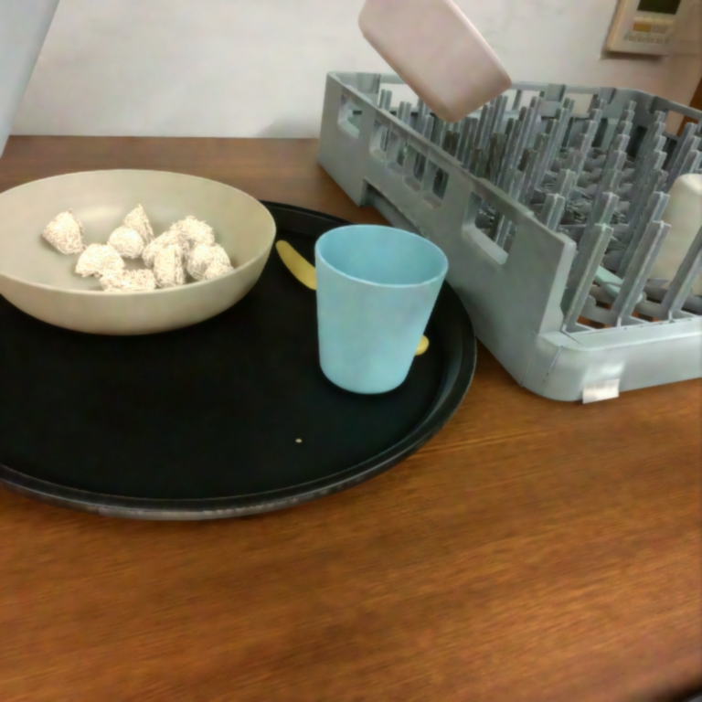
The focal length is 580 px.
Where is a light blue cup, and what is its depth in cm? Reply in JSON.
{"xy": [379, 271], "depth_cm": 37.2}
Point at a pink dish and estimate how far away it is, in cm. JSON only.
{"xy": [442, 41], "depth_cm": 34.9}
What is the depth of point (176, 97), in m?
0.710
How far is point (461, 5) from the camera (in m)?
0.768
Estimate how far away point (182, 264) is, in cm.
42.4
